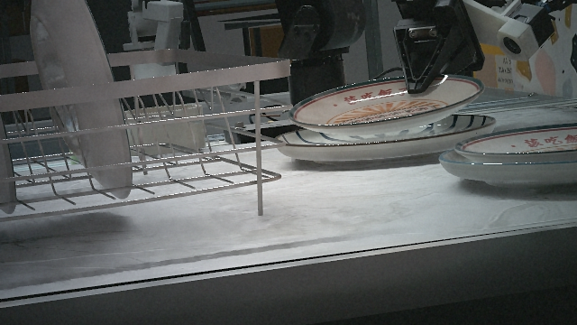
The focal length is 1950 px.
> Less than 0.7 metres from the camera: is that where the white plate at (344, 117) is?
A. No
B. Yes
A
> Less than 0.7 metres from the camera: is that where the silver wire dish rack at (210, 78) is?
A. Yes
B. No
B
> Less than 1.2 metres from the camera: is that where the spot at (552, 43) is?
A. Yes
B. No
B
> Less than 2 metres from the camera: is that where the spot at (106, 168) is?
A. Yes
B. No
A
